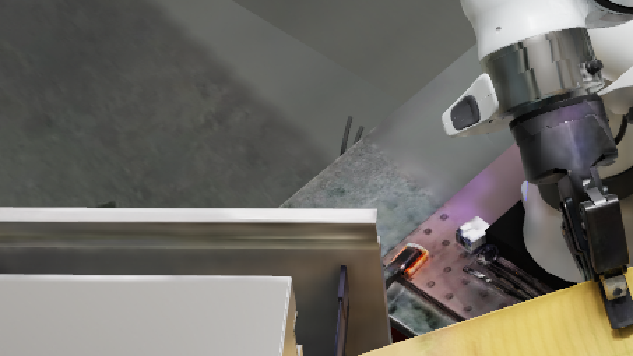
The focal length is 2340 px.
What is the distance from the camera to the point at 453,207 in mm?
2462

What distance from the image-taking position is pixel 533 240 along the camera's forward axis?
235.7 centimetres

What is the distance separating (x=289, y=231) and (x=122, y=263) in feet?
0.510

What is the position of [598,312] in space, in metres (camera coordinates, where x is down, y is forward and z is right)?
(0.103, 1.785, 0.216)

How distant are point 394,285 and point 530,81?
67.2cm

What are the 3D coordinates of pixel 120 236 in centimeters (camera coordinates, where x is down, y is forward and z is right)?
(5.0, 198.1, -16.5)

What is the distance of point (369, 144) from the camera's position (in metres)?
2.552

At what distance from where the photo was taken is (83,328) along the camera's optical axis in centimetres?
145.3

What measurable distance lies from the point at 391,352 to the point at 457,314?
1.948 feet

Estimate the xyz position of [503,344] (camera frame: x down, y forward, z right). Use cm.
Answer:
(12.7, 177.9, 14.3)

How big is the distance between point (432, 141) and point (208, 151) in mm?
1198

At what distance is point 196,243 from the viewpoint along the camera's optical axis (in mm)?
1978

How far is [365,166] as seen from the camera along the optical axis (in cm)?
253.0

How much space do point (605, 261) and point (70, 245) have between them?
0.489 meters

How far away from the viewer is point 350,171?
2.528 meters

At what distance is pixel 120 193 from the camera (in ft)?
12.019

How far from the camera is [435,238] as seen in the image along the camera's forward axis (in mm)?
2435
